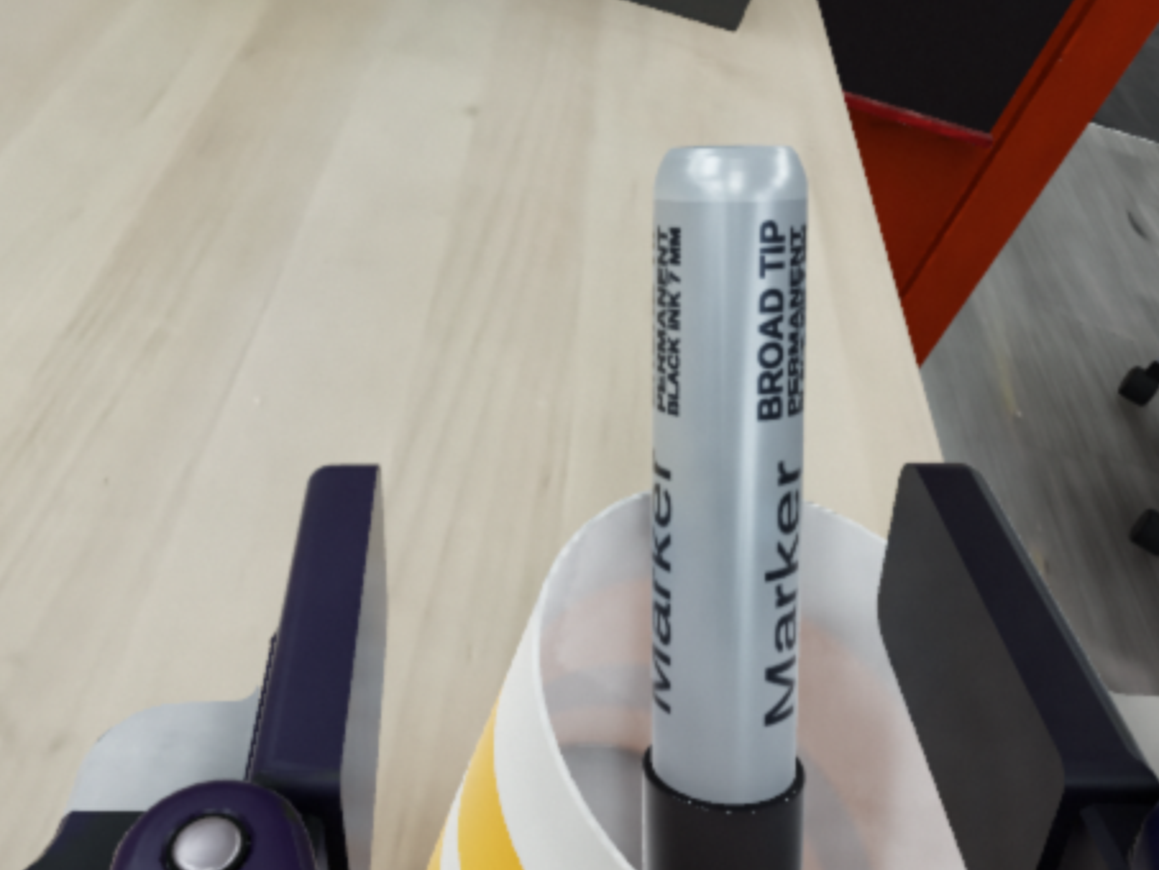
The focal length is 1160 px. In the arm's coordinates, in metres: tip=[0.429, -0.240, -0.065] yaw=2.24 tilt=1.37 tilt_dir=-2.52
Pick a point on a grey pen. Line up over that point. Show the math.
Grey pen: pixel (717, 461)
Spot straight below the gripper: (540, 705)
Error right in the image ≈ 0.020 m
Error up in the image ≈ 0.028 m
Image right, in the arm's axes = (cos(yaw), sin(yaw)) = (cos(2.24), sin(2.24)) = (-0.620, 0.784)
Image up, in the arm's axes = (-sin(yaw), cos(yaw)) = (-0.784, -0.620)
Move = error right * image right + error up * image up = 0.020 * (-0.620, 0.784) + 0.028 * (-0.784, -0.620) = (-0.034, -0.002) m
Goal = tip + move = (0.429, -0.240) + (-0.034, -0.002) = (0.395, -0.242) m
Length of the move = sqrt((-0.034)^2 + (-0.002)^2) = 0.034 m
Already lined up (within 0.02 m)? 0.034 >= 0.02, so no
